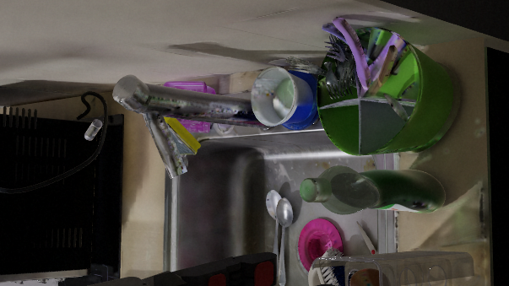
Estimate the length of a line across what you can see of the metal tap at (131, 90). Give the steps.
Real size ≈ 4.6 cm
Edges: (121, 105), (140, 80)
Size in the image = √((140 - 121)² + (105 - 80)²) = 31 px
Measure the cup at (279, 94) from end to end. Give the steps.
Real size ≈ 10.4 cm
Edges: (250, 99), (311, 90)
Size in the image = √((311 - 250)² + (99 - 90)²) = 62 px
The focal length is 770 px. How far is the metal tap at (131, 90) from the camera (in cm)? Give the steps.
Distance = focal length × real size / size in the image = 770 × 4.6 / 31 = 114.3 cm
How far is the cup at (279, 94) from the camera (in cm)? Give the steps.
Distance = focal length × real size / size in the image = 770 × 10.4 / 62 = 129.2 cm
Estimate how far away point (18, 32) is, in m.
1.069
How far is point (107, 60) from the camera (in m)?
1.289
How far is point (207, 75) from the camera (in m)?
1.448
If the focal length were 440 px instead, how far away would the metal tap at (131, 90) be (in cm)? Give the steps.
Distance = focal length × real size / size in the image = 440 × 4.6 / 31 = 65.3 cm
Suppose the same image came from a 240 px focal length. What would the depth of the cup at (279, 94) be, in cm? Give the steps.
Distance = focal length × real size / size in the image = 240 × 10.4 / 62 = 40.3 cm
